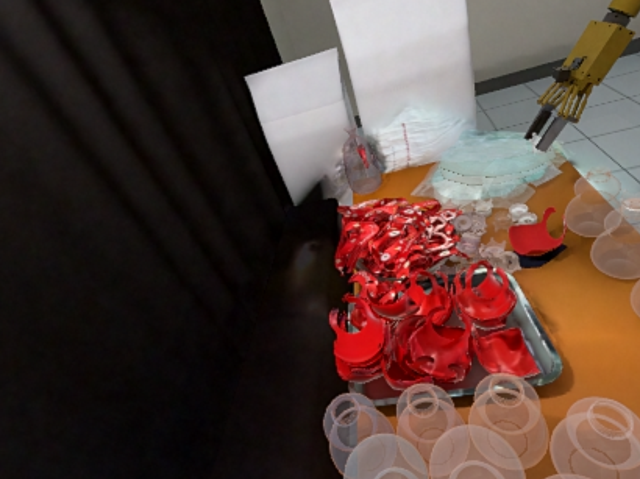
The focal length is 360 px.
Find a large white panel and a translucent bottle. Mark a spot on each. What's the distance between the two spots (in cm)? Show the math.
Large white panel: at (406, 63), depth ≈ 103.3 cm
Translucent bottle: at (366, 177), depth ≈ 111.2 cm
Difference in the image plane ≈ 32.8 cm
Depth difference = 111.2 - 103.3 = 7.9 cm
Total distance = sqrt(difference in the image plane^2 + depth difference^2) = sqrt(32.8^2 + 7.9^2) = 33.7 cm
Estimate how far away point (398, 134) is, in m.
1.141
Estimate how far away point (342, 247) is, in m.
0.800
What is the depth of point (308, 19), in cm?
210.0
